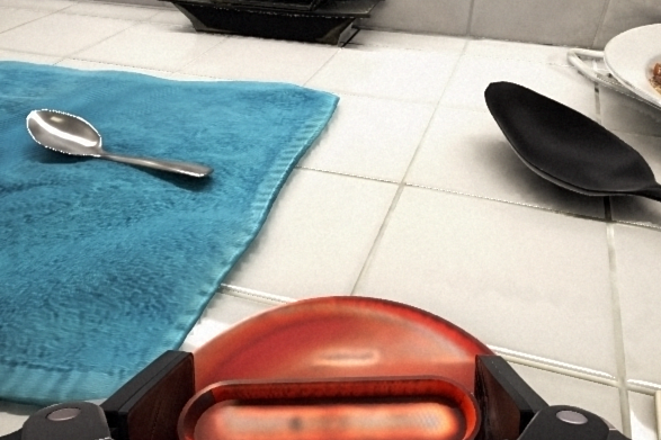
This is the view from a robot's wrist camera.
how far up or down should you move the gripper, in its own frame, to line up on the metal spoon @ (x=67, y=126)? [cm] Up 9.5cm.
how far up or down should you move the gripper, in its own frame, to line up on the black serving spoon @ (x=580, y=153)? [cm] Up 7.8cm.
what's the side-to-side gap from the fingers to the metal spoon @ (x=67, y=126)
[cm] Left 17.7cm.
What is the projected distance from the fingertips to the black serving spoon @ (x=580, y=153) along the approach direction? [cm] Approx. 16.7cm.
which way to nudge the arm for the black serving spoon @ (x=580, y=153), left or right Right.
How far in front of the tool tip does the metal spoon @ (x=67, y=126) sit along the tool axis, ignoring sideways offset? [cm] Approx. 18.1cm.
